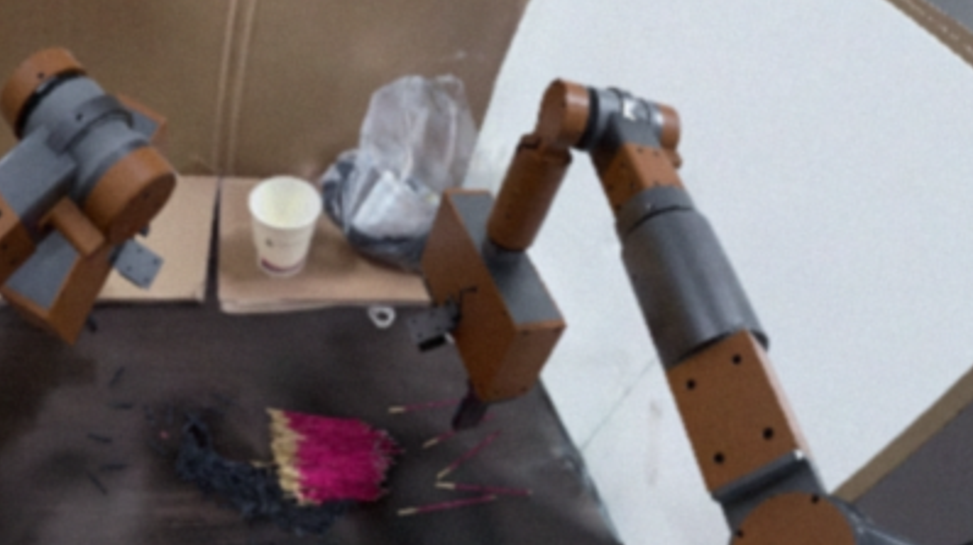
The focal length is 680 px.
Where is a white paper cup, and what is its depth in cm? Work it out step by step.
Location: (275, 250)
Opposite edges: (286, 175), (286, 276)
Span in pixels = 276 − 175 = 101 px
Physical span ≈ 10.5 cm
Depth = focal length × physical span / span in pixels = 680 × 10.5 / 101 = 70.7 cm
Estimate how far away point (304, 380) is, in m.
0.611
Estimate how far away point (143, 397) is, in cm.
52.5
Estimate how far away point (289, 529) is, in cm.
50.5
